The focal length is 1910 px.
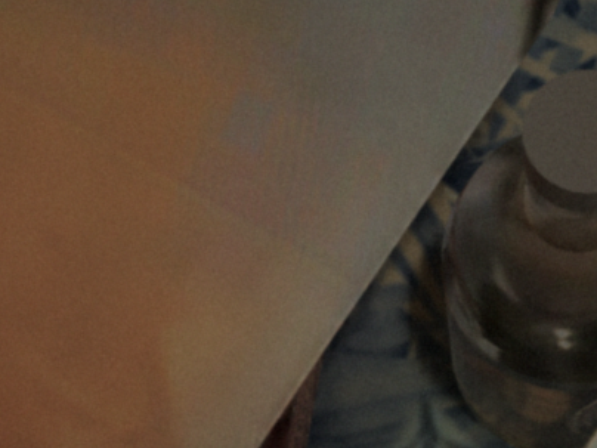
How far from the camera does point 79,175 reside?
50.1 cm

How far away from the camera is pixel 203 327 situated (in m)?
0.485

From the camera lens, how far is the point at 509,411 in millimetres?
554

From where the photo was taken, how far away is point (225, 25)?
50.9cm

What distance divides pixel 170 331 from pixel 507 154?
96 millimetres

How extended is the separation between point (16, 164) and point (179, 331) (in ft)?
0.209

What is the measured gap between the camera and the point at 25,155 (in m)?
0.505

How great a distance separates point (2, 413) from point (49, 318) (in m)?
0.027

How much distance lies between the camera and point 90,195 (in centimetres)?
49.9

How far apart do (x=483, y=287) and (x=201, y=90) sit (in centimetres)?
9.2

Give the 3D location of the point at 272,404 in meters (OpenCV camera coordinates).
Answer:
(-0.006, 0.045, 0.477)

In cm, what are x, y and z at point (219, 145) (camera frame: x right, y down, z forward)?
(-2.1, -2.0, 49.9)

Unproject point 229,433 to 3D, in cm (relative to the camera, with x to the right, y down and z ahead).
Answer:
(-1.7, 5.2, 47.6)

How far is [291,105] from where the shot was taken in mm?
500

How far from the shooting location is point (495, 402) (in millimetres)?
553

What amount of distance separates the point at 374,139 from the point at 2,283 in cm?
10.2

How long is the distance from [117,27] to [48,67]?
0.021 metres

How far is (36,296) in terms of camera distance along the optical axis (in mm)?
493

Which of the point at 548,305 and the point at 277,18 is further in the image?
the point at 277,18
